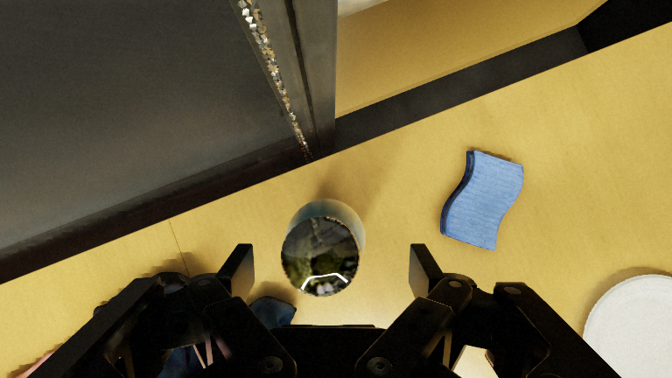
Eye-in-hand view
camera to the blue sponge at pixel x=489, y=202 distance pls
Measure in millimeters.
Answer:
414 millimeters
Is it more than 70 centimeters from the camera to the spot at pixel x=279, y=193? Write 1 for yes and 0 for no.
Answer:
0
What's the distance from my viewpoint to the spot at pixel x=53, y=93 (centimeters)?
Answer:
19.7 centimeters
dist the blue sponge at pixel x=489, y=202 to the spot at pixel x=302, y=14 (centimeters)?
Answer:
31.0 centimeters
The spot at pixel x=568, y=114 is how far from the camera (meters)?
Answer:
0.446 meters
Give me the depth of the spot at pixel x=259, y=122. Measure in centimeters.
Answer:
38.1 centimeters
